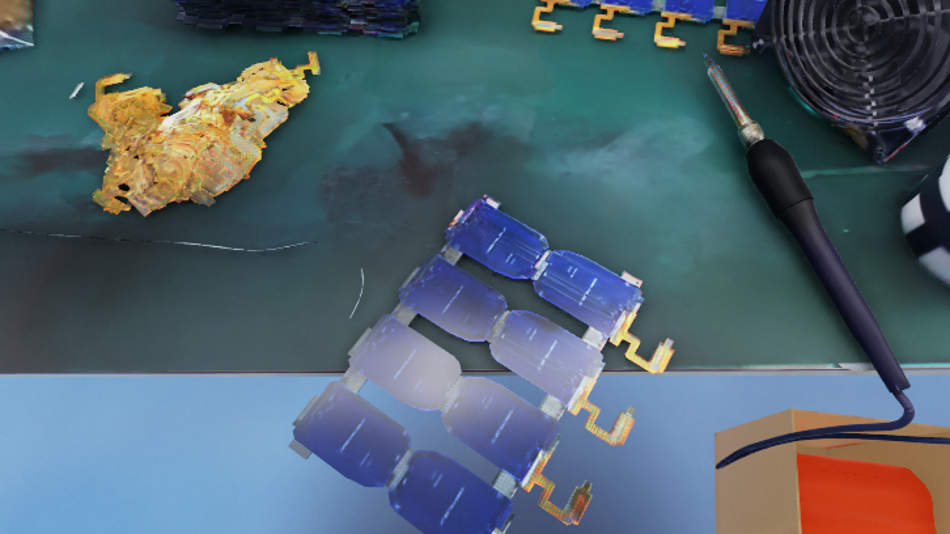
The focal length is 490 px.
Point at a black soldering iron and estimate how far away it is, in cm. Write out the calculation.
Position in the image: (770, 165)
Opposite edges: (718, 65), (887, 389)
Size in the image = sqrt((887 - 718)^2 + (389 - 65)^2) = 365 px
Actual size ≈ 20.6 cm
Depth = focal length * actual size / size in the image = 490 * 20.6 / 365 = 27.7 cm
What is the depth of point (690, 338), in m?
0.261
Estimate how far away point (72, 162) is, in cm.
30.5
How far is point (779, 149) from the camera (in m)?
0.274
